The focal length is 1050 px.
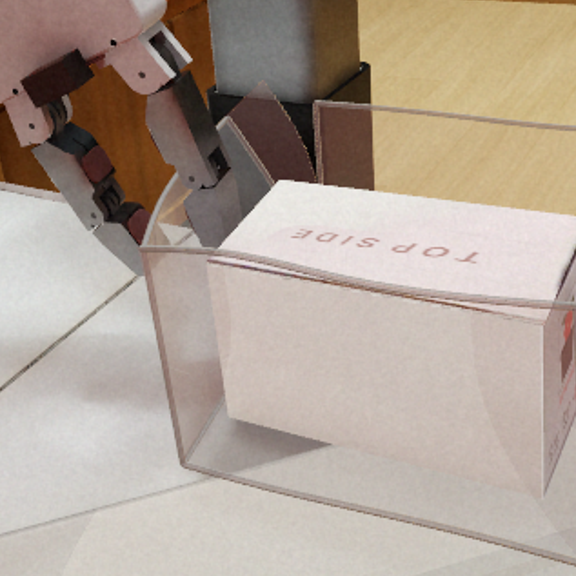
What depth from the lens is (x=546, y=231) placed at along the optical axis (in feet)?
2.220

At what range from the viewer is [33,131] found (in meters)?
0.752

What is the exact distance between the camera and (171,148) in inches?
28.32

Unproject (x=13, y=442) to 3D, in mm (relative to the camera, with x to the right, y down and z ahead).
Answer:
(-196, 110, 745)

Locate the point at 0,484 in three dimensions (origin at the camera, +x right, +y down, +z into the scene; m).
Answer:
(-0.194, 0.133, 0.707)

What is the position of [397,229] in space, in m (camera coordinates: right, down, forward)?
(0.070, -0.038, 0.697)

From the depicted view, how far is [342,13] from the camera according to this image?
1.104 metres

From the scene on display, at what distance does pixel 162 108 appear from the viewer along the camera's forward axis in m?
0.704

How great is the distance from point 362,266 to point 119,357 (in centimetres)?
25.4

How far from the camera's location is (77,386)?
31.49 inches

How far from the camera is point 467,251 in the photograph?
66.6 cm

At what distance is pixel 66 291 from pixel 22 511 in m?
0.281

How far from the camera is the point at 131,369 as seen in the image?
0.814 metres

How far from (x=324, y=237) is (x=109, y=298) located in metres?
0.278

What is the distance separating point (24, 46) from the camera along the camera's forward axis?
0.712m
